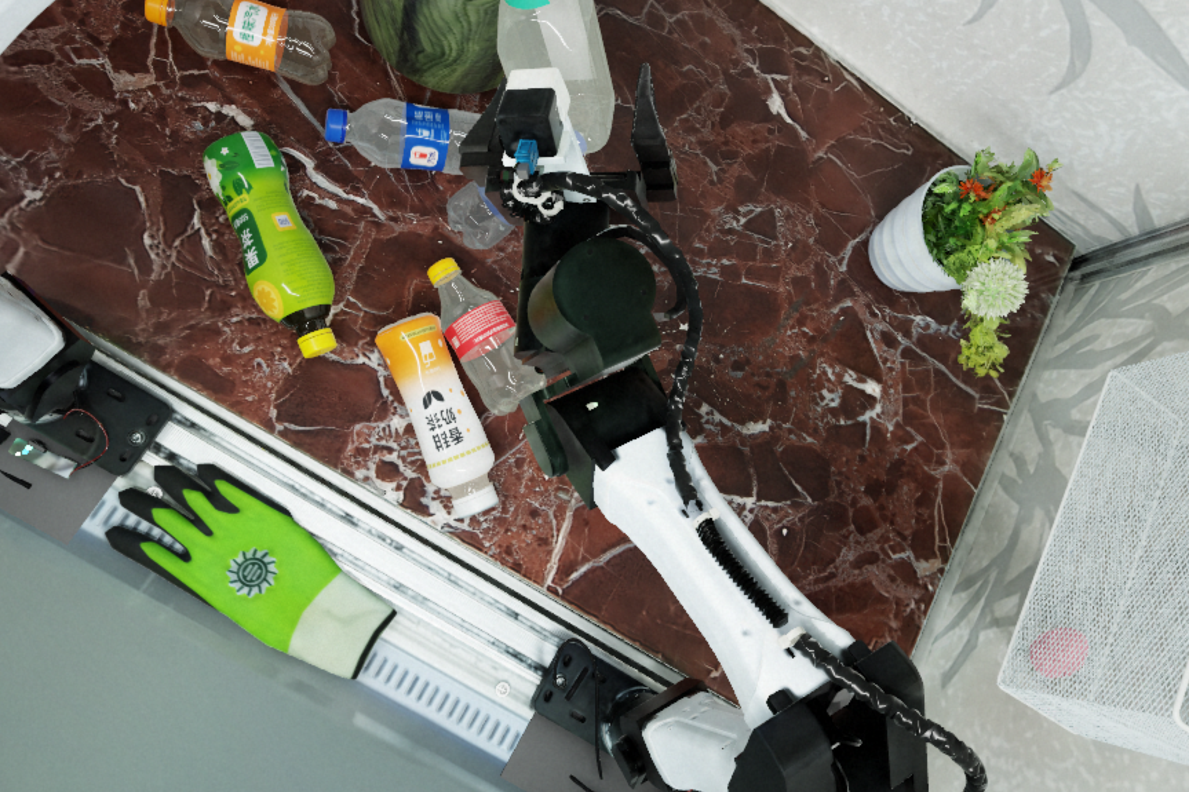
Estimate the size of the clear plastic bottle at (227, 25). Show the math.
Real span ≈ 14.1 cm
Edges: (167, 9), (328, 53)
Span in pixels = sqrt((328 - 167)^2 + (53 - 9)^2) = 167 px
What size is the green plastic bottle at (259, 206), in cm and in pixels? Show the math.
Real span ≈ 18.0 cm
Edges: (229, 135), (312, 331)
Span in pixels = sqrt((312 - 229)^2 + (331 - 135)^2) = 213 px
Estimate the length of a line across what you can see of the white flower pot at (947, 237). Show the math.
Real span ≈ 17.1 cm
Edges: (879, 223), (1026, 270)
Span in pixels = sqrt((1026 - 879)^2 + (270 - 223)^2) = 154 px
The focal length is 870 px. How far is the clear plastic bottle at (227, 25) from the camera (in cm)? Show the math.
Distance = focal length * real span / span in pixels = 870 * 14.1 / 167 = 73.5 cm
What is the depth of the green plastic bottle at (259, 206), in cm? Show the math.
Distance = focal length * real span / span in pixels = 870 * 18.0 / 213 = 73.5 cm
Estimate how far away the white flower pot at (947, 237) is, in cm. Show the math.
Distance = focal length * real span / span in pixels = 870 * 17.1 / 154 = 96.6 cm
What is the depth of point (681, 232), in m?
0.94
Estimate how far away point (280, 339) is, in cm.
79.5
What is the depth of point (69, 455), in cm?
72.6
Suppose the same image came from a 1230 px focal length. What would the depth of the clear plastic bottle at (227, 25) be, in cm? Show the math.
Distance = focal length * real span / span in pixels = 1230 * 14.1 / 167 = 103.9 cm
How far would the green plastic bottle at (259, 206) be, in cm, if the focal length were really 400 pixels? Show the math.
Distance = focal length * real span / span in pixels = 400 * 18.0 / 213 = 33.8 cm
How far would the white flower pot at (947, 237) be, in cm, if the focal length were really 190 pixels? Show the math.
Distance = focal length * real span / span in pixels = 190 * 17.1 / 154 = 21.1 cm
